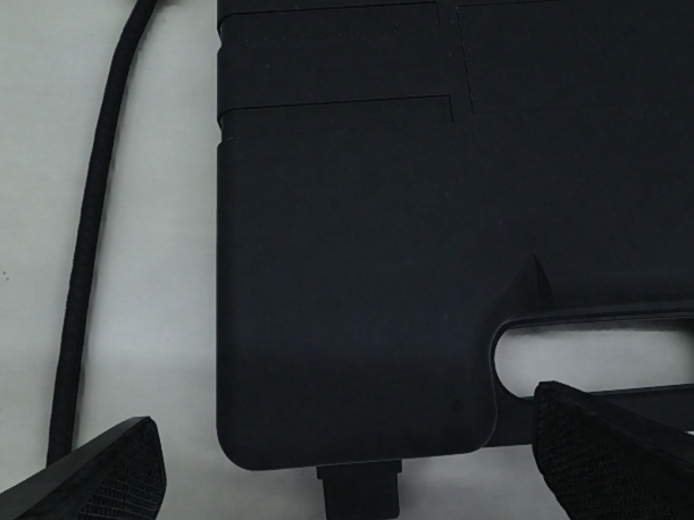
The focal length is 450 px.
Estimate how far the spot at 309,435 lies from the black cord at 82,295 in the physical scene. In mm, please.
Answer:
Just about 124 millimetres.
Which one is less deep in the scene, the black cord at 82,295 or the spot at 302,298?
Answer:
That's the spot at 302,298.
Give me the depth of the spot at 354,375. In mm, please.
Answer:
About 127 millimetres.
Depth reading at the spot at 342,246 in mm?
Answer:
Roughly 137 millimetres.
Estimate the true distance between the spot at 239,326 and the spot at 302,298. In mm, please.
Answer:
My estimate is 20 millimetres.
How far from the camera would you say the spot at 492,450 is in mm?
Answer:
177 millimetres, roughly.
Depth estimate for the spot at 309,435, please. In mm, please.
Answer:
About 123 millimetres from the camera.
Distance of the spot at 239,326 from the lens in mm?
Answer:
Depth: 131 millimetres.
